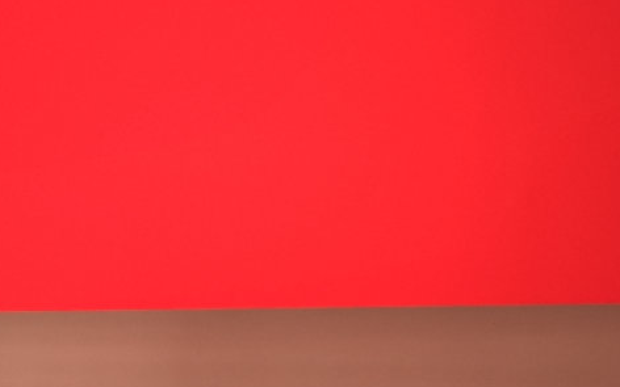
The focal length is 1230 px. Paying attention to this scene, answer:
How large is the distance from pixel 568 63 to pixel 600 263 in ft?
0.13

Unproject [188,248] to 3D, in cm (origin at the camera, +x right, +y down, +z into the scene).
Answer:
(-2.5, 1.1, 25.0)

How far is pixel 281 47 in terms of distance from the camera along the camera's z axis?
0.806 ft

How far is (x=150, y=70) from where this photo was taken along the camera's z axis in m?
0.24

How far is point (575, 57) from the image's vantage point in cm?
24.8

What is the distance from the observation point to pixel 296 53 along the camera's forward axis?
0.25 m

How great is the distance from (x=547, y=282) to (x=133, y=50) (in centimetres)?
9.6

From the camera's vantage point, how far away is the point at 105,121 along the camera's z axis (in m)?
0.25

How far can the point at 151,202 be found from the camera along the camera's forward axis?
9.79 inches

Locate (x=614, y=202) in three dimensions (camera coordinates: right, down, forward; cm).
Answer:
(6.1, 0.2, 25.2)

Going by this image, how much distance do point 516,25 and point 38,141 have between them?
0.10 metres

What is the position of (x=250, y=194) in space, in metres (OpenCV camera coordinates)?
(-0.012, 0.000, 0.249)

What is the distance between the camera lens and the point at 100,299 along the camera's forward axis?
25.1 cm

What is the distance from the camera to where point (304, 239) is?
25.1 cm

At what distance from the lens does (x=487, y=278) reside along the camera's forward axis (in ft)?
0.83

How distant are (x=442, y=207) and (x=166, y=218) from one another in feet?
0.18
